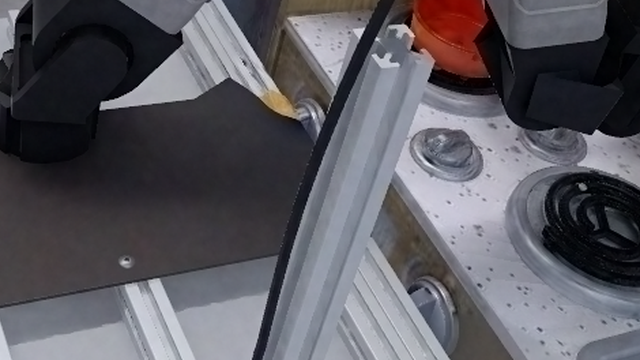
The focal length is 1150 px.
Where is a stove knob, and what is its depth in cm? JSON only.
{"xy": [436, 142], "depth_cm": 81.1}
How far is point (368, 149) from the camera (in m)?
0.37
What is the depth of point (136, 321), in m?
0.58
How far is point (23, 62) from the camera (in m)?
0.64
